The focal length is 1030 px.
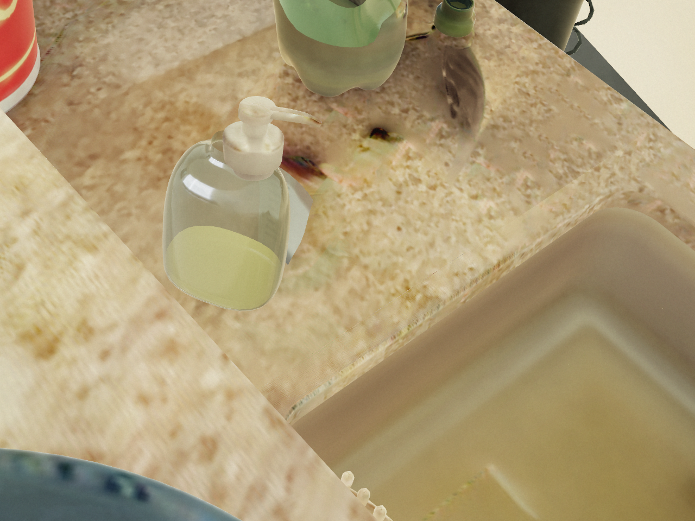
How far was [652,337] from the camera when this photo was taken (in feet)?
2.67

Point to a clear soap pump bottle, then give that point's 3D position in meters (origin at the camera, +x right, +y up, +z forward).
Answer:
(223,236), at (-0.069, 0.013, 0.580)

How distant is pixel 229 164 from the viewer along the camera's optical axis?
1.808 feet

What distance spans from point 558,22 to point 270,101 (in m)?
0.93

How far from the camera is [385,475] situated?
27.94 inches

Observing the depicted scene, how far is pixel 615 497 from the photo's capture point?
72.8cm

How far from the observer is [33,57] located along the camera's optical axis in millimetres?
725

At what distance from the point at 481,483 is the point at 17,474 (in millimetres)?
573

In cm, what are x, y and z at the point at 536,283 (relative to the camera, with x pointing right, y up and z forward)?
(14.1, -1.7, 77.6)

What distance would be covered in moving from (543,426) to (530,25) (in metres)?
0.76

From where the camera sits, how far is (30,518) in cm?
18.4

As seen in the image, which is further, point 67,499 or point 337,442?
point 337,442

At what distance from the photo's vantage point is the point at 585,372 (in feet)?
2.59

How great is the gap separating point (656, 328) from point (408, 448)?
232mm

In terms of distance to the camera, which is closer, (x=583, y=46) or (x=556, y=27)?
(x=556, y=27)

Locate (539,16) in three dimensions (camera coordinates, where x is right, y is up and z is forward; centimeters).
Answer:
(25.3, 32.0, 135.7)

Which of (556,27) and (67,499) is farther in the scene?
(556,27)

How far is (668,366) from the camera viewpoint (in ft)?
2.64
